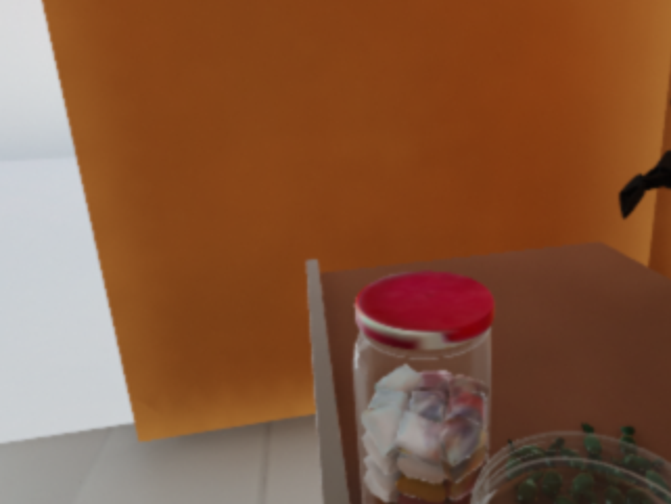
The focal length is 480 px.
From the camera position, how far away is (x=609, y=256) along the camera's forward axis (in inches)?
35.87

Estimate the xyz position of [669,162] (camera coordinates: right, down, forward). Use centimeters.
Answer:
(61.3, -16.1, 74.2)

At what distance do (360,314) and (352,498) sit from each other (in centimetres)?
20.3

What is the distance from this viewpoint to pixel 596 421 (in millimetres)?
509

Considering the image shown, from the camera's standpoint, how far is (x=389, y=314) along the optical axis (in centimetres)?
37.1

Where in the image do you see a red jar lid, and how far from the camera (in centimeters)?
(412,312), 36.9 centimeters

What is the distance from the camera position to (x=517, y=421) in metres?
0.529

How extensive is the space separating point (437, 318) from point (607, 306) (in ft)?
1.756

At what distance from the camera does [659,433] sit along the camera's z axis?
0.478m

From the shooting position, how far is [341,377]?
2.135 feet

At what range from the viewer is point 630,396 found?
53.6 centimetres

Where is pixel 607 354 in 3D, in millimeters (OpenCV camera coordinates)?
(393, 136, 615)

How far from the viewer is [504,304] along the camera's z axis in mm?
778
